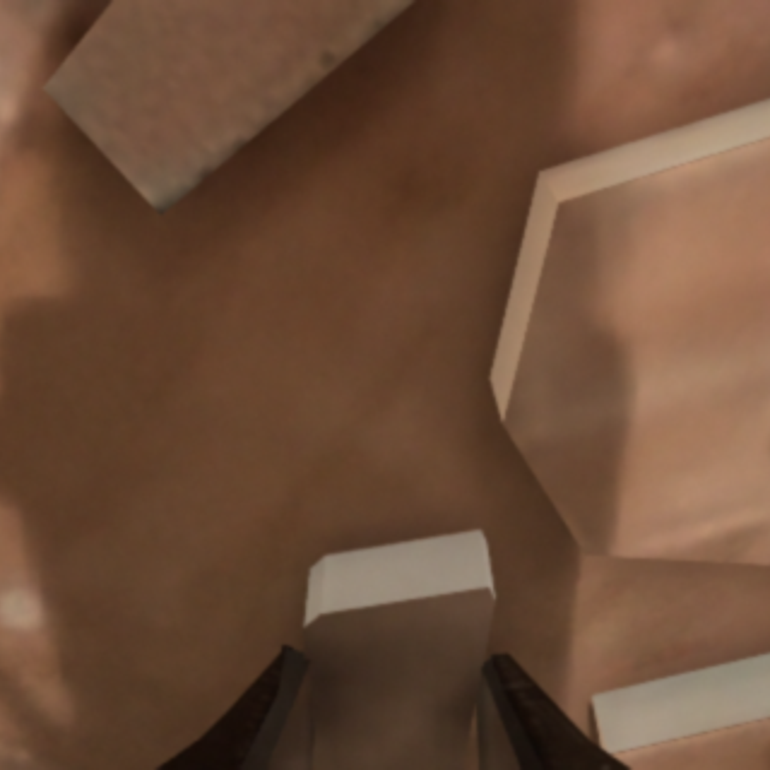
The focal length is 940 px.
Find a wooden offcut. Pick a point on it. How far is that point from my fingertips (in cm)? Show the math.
Where the fingertips would meet: pixel (391, 646), depth ~ 13.9 cm
Wooden offcut: pixel (727, 258), depth ~ 11.1 cm
Forward = object depth - fingertip depth = 11.1 - 13.9 = -2.8 cm
Right of the fingertips ~ 4.0 cm
Down from the fingertips ~ -5.4 cm
Distance = sqrt(forward**2 + right**2 + down**2) = sqrt((-2.8)**2 + 4.0**2 + (-5.4)**2) = 7.3 cm
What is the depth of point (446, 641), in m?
0.14
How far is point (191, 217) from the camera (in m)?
0.12
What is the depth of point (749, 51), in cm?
11.2
